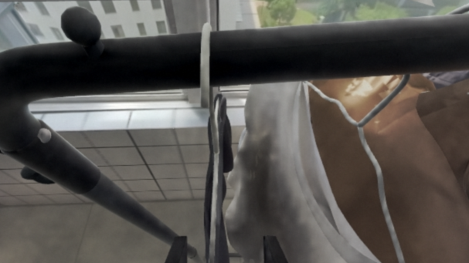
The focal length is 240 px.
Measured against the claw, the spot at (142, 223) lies left.
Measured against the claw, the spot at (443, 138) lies right.
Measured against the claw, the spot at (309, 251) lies right.
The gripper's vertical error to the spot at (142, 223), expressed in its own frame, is 52 mm down.
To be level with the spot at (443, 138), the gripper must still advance 75 mm.
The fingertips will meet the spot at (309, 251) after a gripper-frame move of 84 mm right, 54 mm down and 98 mm forward.
